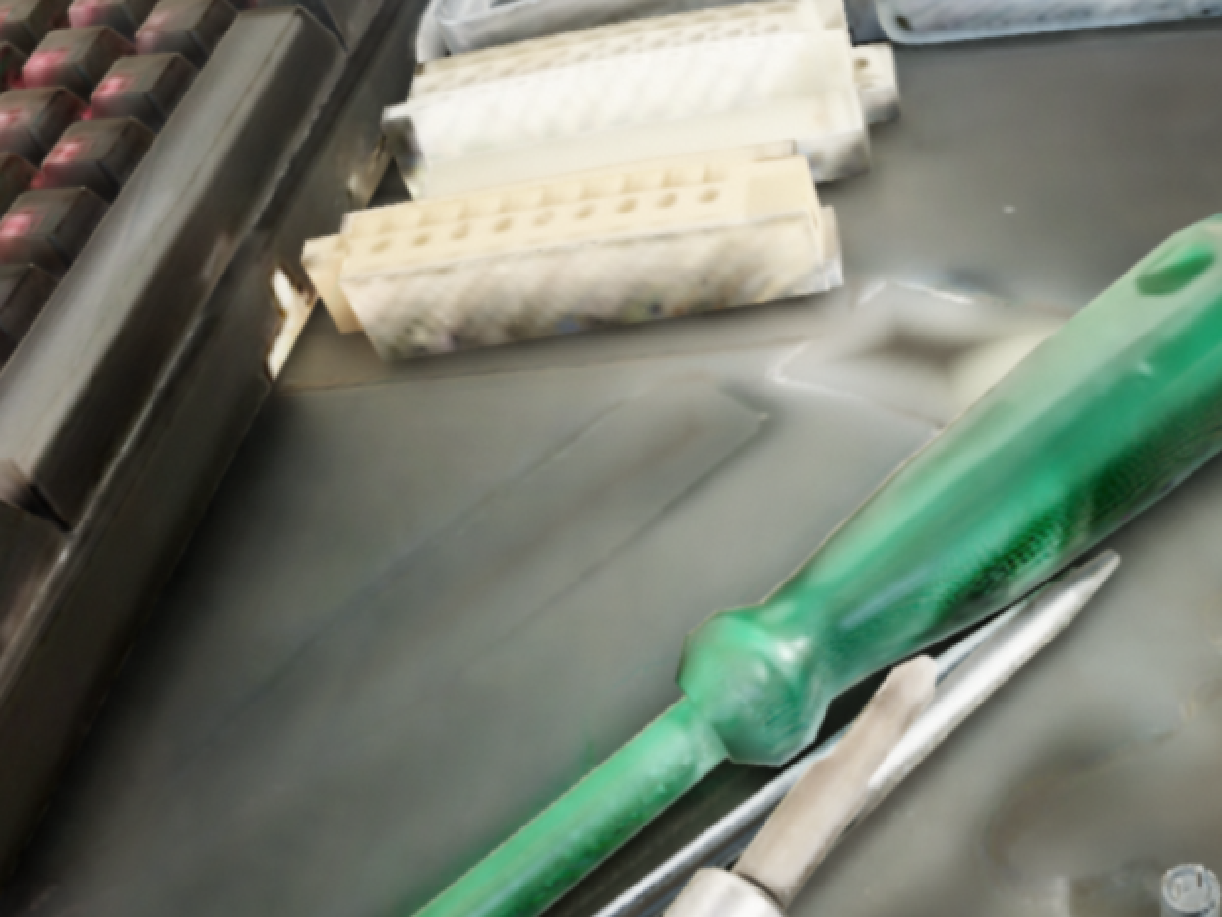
How far apart are the long green screwdriver at pixel (1177, 355) and the beige terminal block at pixel (530, 227) in real space, point to point?
A: 2.4 inches
B: 4.4 inches
C: 1.4 inches
D: 7.8 inches
Answer: B
When you look at this photo, can you tell me which of the two, the long green screwdriver at pixel (1177, 355) or the beige terminal block at pixel (530, 227), is positioned farther away from the camera that took it?
A: the beige terminal block
B: the long green screwdriver
Answer: A
